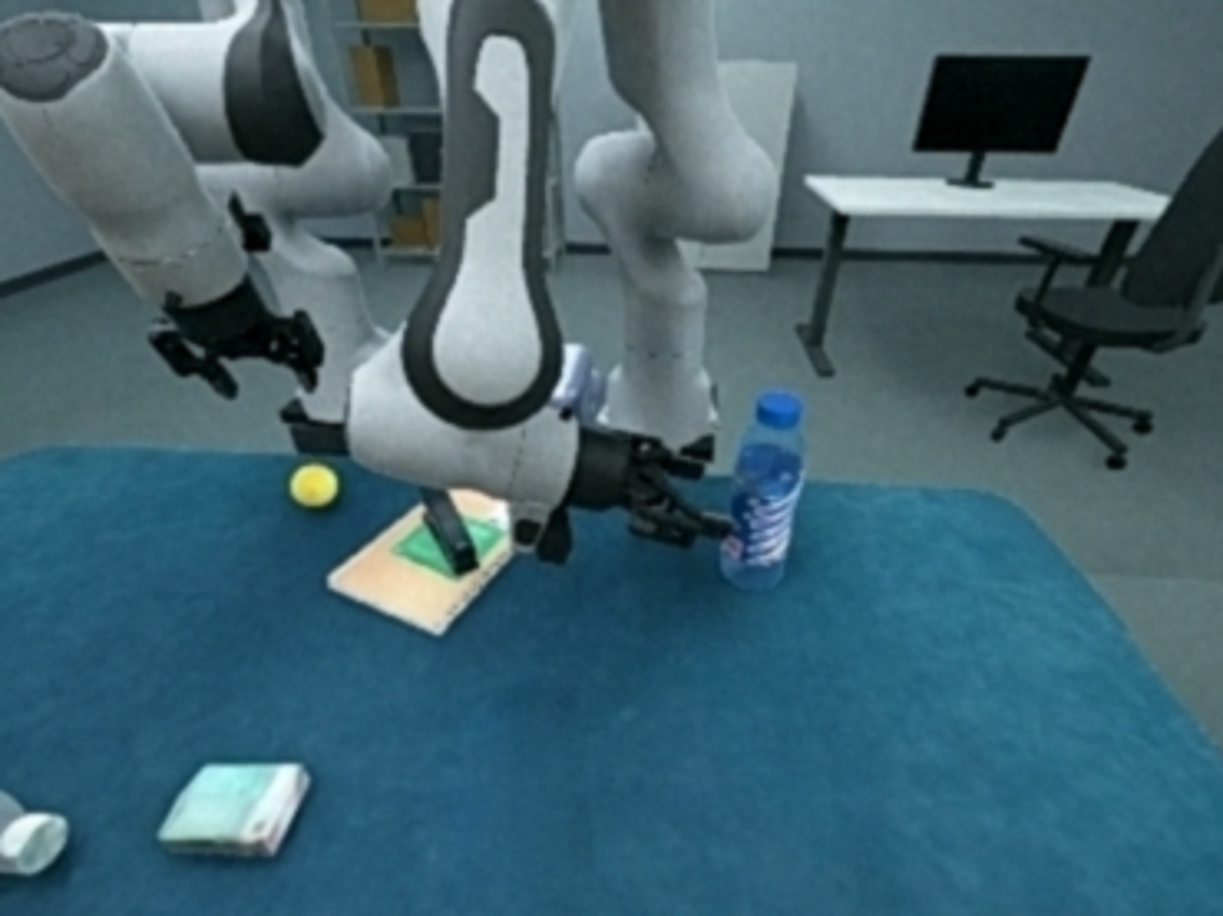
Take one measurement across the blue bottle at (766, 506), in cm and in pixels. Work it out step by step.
Actual size ≈ 6.0 cm
Edges: (730, 501), (792, 510)
Size in pixels = √((792 - 730)² + (510 - 501)²) = 63 px
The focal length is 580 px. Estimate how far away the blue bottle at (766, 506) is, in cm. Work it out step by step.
Distance from the camera = focal length × actual size / size in pixels = 580 × 6.0 / 63 = 55.2 cm
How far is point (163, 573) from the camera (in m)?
0.64
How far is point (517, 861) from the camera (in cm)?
41.0
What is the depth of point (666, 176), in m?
0.63
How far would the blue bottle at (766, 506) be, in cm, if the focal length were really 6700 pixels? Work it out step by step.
Distance from the camera = focal length × actual size / size in pixels = 6700 × 6.0 / 63 = 638.1 cm
